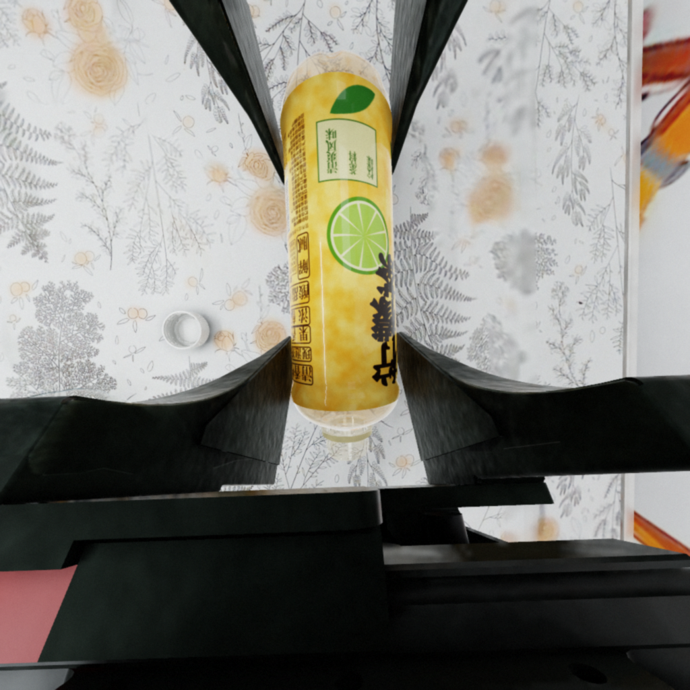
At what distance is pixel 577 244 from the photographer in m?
0.213

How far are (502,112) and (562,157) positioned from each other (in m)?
0.068

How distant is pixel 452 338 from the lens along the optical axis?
0.214 m

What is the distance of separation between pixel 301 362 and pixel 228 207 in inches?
6.78

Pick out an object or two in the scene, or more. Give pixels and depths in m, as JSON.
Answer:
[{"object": "yellow bottle", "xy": [362, 330], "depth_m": 0.108}, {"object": "white bottle cap", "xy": [194, 325], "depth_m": 0.201}]

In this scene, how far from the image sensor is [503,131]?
204 mm

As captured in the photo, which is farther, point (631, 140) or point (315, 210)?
point (631, 140)

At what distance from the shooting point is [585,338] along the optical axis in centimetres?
21.9

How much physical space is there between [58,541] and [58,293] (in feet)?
0.946

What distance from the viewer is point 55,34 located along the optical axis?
185 mm

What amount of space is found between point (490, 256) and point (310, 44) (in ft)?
0.778

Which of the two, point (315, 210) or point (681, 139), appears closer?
point (315, 210)

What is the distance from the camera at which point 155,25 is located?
7.39 inches

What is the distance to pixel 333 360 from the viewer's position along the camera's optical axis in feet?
0.352

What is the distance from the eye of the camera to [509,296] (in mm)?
213

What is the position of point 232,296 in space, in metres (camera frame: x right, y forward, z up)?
(-0.100, 0.203, 0.043)

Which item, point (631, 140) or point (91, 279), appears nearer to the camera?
point (91, 279)

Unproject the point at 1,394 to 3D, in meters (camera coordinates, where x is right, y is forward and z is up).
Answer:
(-0.301, 0.200, -0.043)
